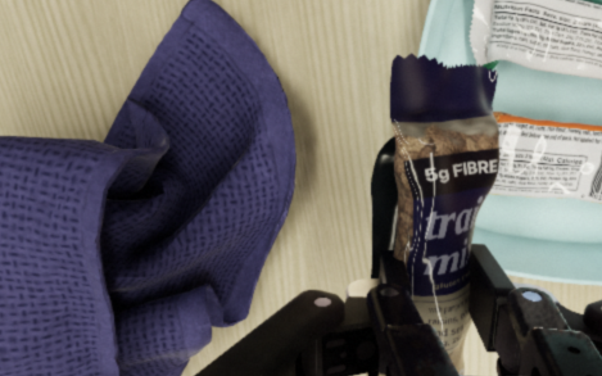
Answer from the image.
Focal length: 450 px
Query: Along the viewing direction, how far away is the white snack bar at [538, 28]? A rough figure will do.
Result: 0.20 metres
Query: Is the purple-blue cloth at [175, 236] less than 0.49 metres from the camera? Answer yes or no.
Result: yes
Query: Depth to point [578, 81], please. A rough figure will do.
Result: 0.23 metres
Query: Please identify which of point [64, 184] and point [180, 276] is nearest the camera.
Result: point [64, 184]
